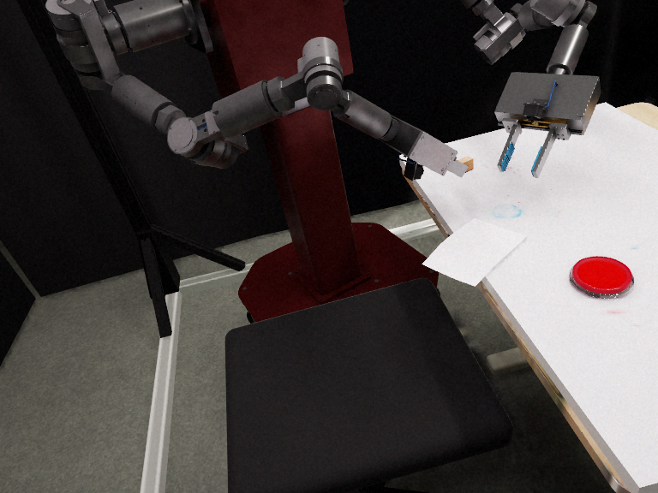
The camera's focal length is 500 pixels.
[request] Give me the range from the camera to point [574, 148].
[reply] 102.6 cm.
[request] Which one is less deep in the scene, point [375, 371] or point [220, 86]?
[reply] Point [375, 371].
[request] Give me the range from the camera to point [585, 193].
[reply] 89.8 cm.
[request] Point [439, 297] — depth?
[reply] 102.1 cm.
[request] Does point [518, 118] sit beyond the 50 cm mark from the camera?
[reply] Yes.
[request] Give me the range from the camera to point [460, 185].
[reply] 99.5 cm.
